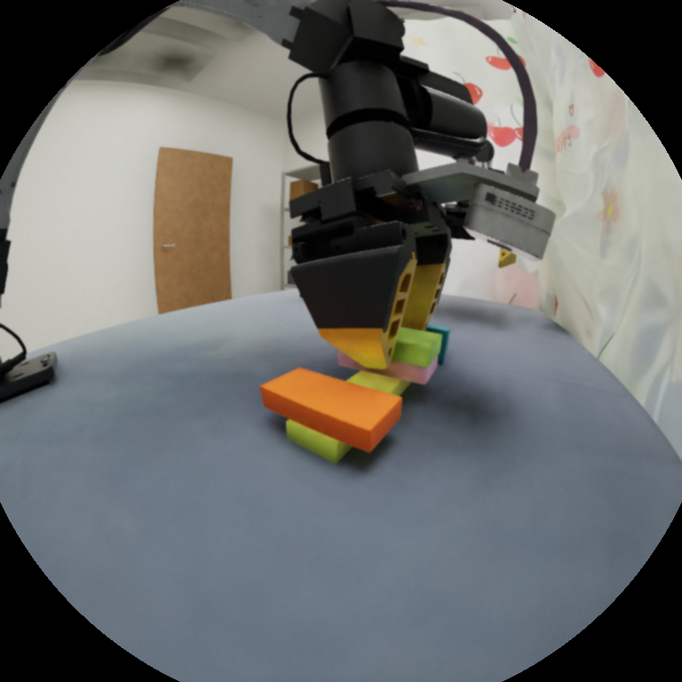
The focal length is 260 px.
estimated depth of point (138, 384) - 6 inches
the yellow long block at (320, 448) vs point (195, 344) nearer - the yellow long block at (320, 448)
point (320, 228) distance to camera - 5 inches
